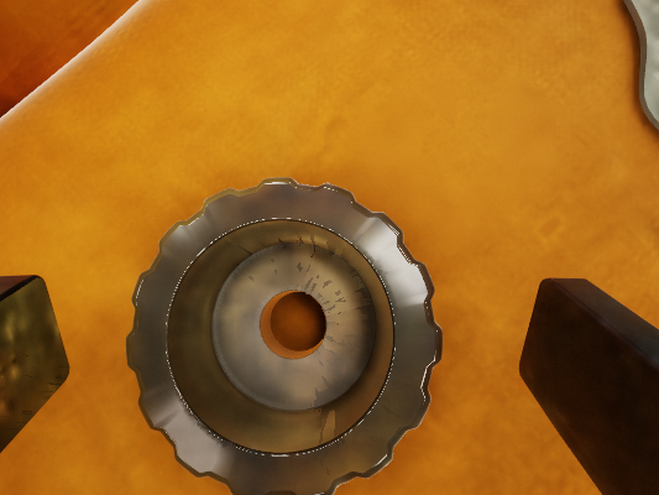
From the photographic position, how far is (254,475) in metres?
0.06

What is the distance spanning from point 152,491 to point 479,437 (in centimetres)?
8.4

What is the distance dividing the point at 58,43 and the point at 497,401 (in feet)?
0.65

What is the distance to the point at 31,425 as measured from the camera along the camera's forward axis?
0.10 m

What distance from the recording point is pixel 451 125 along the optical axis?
0.337ft

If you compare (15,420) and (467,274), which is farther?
(467,274)

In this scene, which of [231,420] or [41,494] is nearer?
[231,420]

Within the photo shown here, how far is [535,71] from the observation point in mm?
104

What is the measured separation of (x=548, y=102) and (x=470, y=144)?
24 mm

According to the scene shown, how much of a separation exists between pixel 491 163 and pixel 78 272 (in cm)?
11.8

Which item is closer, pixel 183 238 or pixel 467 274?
pixel 183 238

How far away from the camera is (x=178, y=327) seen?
70 millimetres

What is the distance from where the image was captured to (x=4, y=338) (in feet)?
0.18

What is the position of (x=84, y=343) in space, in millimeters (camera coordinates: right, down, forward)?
(-67, 26, 99)

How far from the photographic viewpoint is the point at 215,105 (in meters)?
0.11

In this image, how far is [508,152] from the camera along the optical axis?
10.1cm

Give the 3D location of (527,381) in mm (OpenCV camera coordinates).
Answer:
(36, 24, 69)
